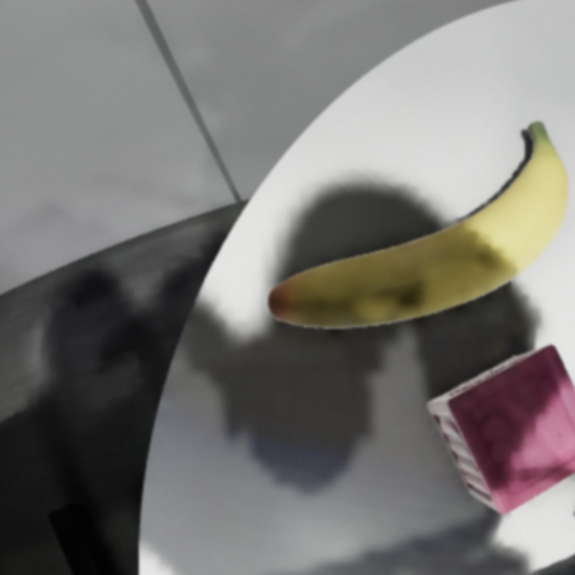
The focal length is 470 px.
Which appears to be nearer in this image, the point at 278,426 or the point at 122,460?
the point at 278,426

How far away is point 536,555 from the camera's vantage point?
0.630 feet

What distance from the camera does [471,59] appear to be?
272 mm

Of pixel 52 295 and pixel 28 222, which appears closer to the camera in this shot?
pixel 28 222

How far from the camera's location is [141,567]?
0.218 m

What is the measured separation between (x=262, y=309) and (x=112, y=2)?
489mm

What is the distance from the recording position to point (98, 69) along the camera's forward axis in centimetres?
59.1

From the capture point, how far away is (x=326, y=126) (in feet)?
0.881

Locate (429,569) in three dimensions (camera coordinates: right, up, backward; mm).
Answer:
(69, -139, -199)

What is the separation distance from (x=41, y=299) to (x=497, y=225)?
114.3cm

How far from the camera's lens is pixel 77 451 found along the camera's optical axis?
0.985 m

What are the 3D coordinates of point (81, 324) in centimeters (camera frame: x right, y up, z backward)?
(-48.9, -7.0, -106.0)

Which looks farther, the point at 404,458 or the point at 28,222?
the point at 28,222

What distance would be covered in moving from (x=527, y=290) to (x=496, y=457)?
0.105 metres

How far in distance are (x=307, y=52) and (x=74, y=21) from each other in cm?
33.7

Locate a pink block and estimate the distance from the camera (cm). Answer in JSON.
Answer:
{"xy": [508, 441], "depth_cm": 16.3}

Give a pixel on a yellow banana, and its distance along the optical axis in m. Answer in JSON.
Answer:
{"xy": [359, 282], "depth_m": 0.207}

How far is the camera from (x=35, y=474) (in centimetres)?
98.6

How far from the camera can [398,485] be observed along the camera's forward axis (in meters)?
0.212
